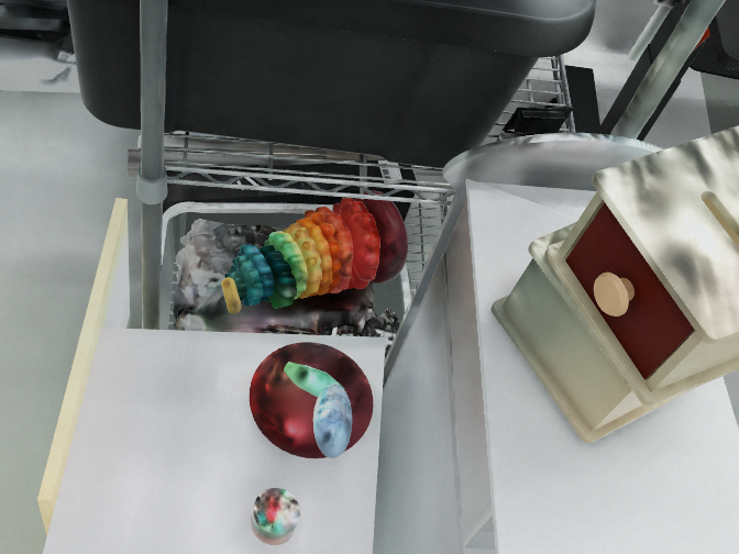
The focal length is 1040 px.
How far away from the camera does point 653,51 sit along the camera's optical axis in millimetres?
1843

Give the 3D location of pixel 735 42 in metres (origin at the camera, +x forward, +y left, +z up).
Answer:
(1.418, -0.476, 0.309)

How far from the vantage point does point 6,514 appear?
1.68 metres

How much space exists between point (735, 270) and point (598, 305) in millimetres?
109

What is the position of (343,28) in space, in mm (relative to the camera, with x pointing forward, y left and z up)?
(999, 25, 240)

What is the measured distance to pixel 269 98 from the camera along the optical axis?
115.1 centimetres

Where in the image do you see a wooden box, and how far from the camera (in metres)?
(537, 306), 1.015 metres

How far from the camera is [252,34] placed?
1.06m

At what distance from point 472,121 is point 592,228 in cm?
30.2

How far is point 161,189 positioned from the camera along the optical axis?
1.19 metres

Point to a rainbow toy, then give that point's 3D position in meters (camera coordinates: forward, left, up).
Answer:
[285,264], at (1.582, 0.129, 0.019)

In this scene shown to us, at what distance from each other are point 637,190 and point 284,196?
98.2 cm

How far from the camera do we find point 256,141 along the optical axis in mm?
1237

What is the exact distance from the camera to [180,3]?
972 millimetres

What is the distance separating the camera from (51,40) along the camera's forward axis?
194.9 centimetres
